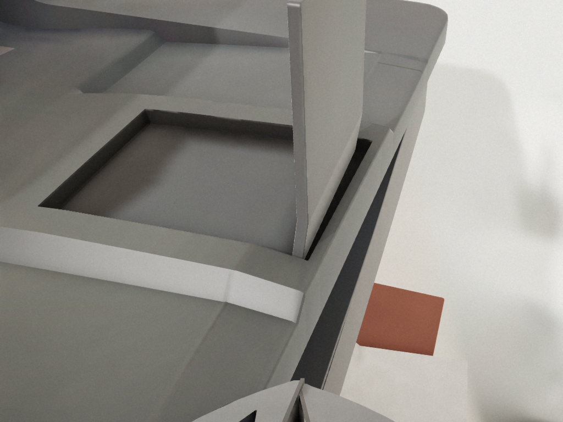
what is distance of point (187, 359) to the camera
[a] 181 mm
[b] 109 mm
a
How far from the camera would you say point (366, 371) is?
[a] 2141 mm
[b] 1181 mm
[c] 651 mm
c
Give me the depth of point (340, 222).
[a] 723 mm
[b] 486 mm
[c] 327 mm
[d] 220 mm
d
